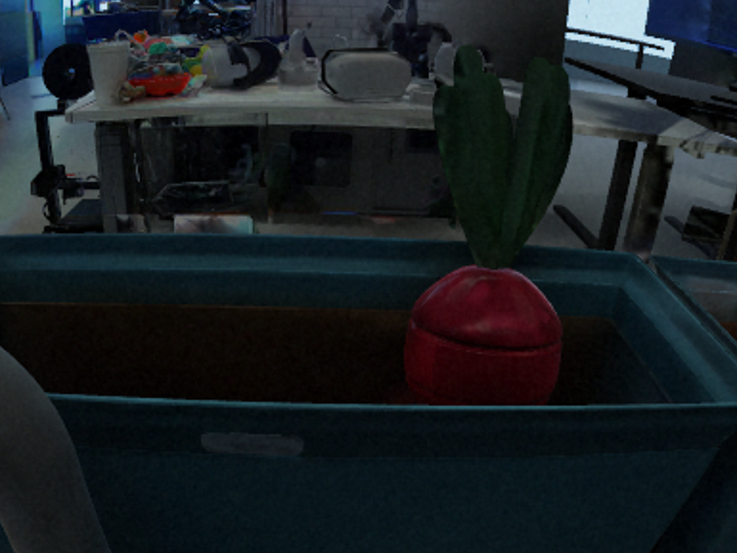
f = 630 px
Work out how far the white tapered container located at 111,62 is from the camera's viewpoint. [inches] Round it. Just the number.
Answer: 43
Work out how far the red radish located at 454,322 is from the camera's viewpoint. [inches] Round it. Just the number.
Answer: 7
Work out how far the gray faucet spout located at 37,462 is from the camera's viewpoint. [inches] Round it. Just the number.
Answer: 4
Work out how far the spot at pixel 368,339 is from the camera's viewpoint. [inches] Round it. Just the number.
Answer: 9
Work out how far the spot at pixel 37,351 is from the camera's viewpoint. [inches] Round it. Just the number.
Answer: 8
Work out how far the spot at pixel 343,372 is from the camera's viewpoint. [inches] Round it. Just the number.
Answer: 9
